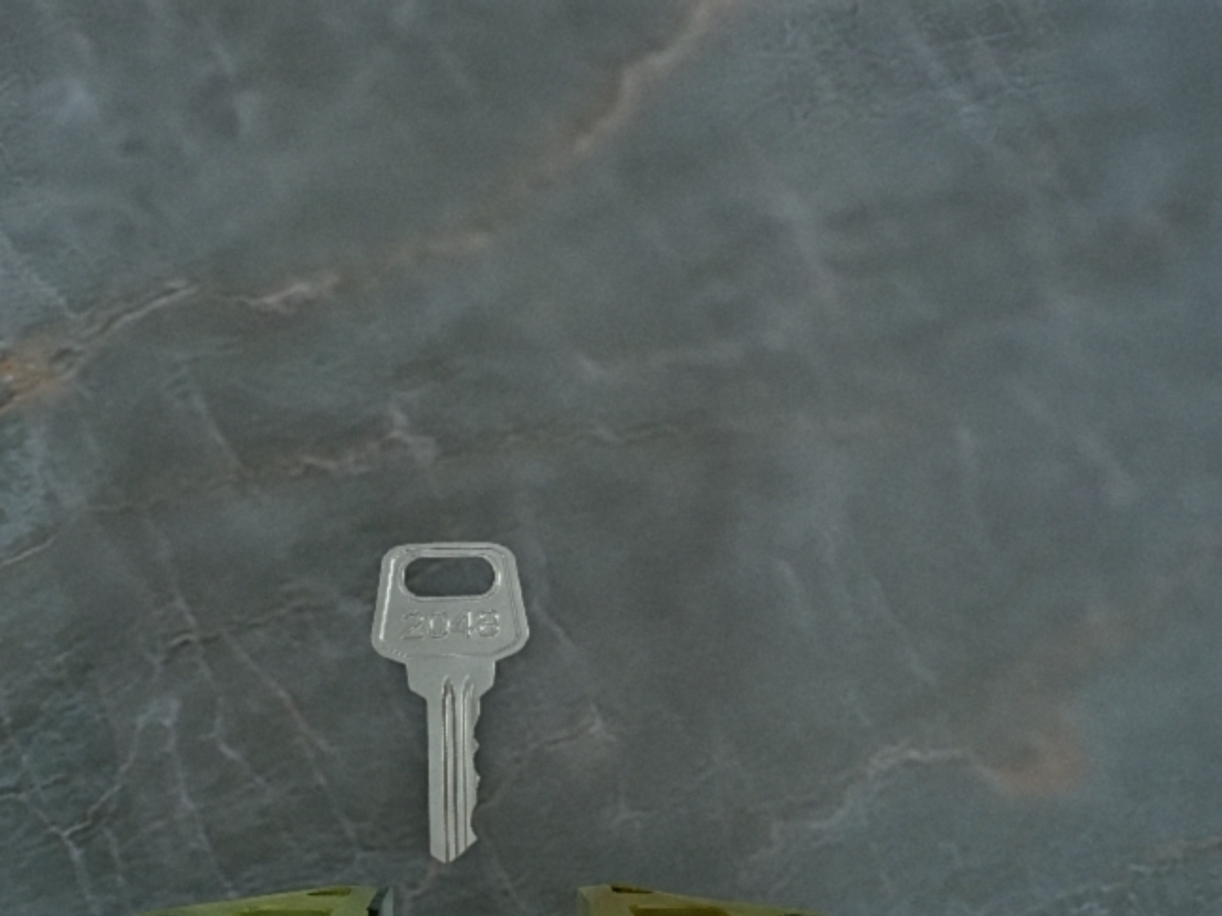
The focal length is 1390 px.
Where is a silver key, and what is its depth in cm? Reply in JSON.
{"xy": [463, 650], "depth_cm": 22.1}
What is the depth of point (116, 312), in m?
0.215
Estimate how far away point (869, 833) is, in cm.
23.4
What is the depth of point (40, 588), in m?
0.214
